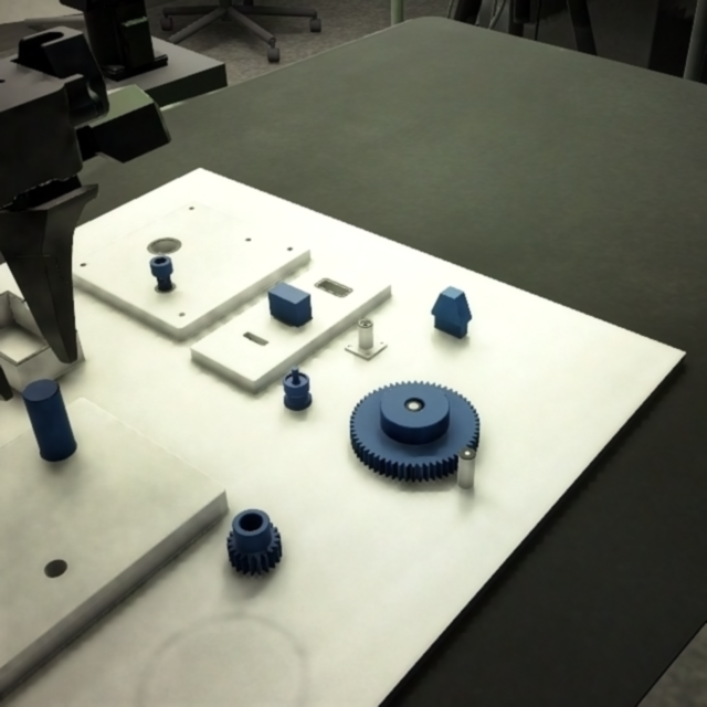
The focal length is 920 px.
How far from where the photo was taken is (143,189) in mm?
681

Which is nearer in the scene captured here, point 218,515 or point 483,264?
point 218,515

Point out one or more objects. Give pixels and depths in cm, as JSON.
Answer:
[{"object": "small blue bolt", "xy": [165, 272], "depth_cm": 53.1}, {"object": "small blue block", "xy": [455, 308], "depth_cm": 49.7}, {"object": "small blue stepped cylinder", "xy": [294, 398], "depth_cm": 46.1}]

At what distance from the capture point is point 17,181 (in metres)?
0.308

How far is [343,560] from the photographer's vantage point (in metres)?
0.386

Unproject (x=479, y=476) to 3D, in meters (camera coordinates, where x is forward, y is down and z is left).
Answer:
(0.423, 0.057, -0.058)

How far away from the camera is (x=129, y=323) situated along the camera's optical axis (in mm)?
532

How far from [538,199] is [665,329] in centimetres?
16.7

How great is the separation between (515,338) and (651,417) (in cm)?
8.6

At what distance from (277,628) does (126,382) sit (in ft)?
0.595

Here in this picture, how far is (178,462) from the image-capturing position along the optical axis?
1.369 ft

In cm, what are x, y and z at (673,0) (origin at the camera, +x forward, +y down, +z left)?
(154.7, -59.6, -54.0)

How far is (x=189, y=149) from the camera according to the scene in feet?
2.411

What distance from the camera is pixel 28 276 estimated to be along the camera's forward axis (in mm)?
399

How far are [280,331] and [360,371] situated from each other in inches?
2.05

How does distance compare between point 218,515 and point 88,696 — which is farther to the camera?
point 218,515

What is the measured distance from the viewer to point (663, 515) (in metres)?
0.409

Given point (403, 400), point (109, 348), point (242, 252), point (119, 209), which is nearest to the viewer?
point (403, 400)
